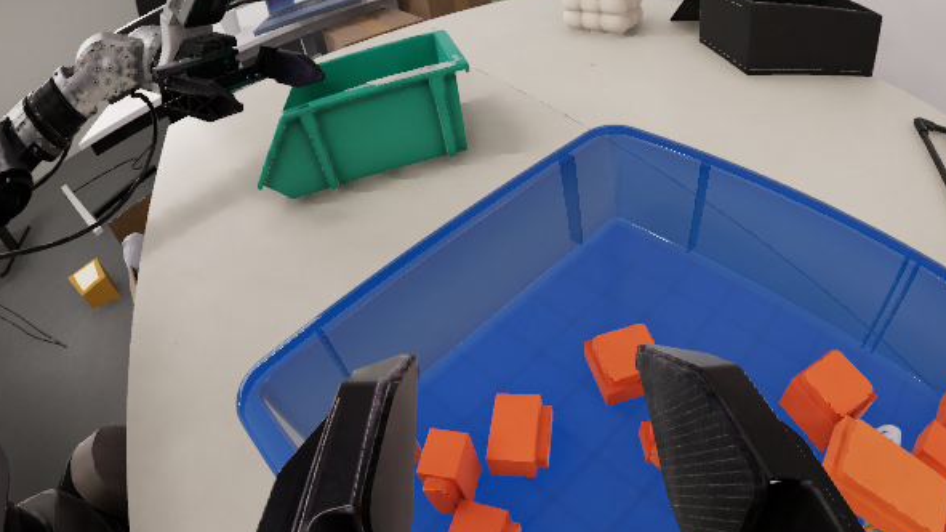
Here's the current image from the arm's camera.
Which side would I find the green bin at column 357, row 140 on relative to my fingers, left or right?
Left
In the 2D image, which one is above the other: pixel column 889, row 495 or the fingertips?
The fingertips
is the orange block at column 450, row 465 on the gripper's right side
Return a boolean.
False
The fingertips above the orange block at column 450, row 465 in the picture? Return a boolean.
True
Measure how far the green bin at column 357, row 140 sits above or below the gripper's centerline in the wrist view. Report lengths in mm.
14 millimeters up
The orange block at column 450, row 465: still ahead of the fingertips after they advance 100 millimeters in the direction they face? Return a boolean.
False
